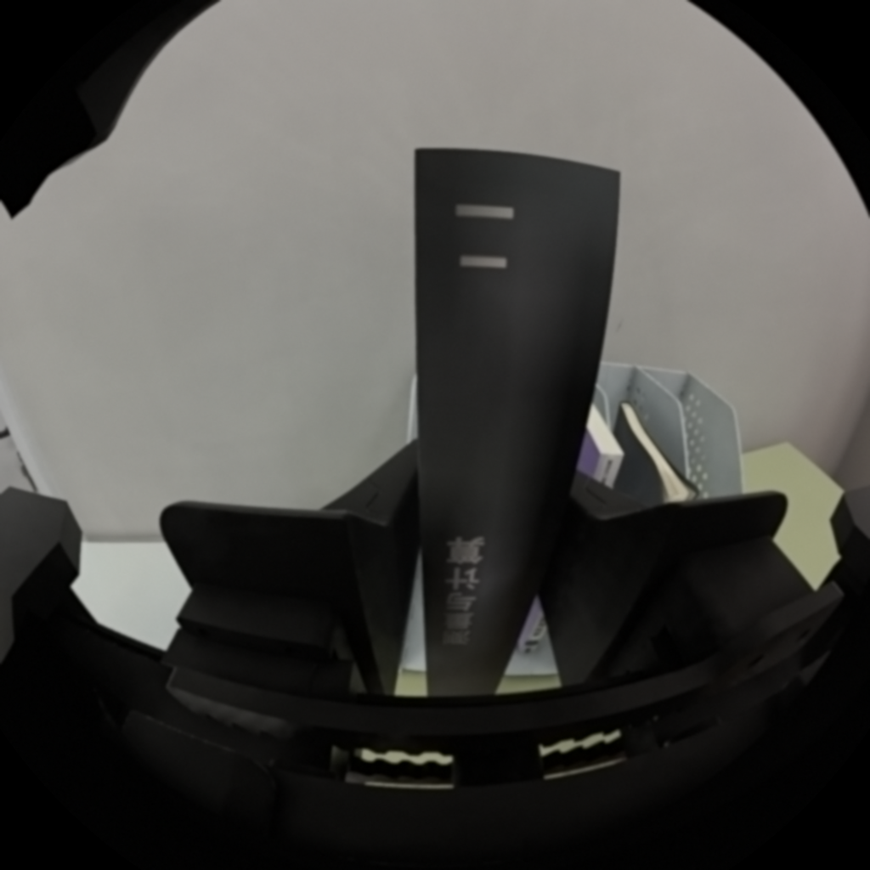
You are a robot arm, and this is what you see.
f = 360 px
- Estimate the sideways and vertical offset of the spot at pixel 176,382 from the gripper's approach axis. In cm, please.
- 32.0 cm left, then 4.4 cm down.
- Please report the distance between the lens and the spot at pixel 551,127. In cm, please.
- 28.8 cm.
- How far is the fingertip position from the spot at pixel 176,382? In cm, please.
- 40.9 cm.
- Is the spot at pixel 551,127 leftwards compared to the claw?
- No.
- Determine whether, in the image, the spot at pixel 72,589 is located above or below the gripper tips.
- Below.
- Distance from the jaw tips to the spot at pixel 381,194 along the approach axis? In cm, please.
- 28.2 cm.
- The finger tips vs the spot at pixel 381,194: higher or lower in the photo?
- Lower.
